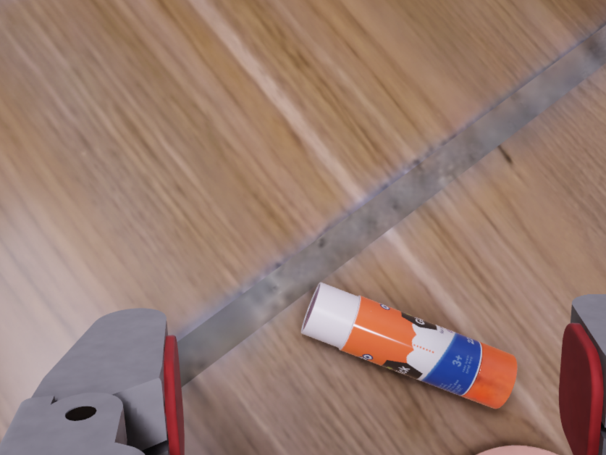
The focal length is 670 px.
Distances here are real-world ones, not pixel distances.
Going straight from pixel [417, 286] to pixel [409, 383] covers 0.048 metres.
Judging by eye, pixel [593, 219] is 0.364 metres from the camera.
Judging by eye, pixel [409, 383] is 0.322 metres from the camera.
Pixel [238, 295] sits 0.322 metres from the camera.
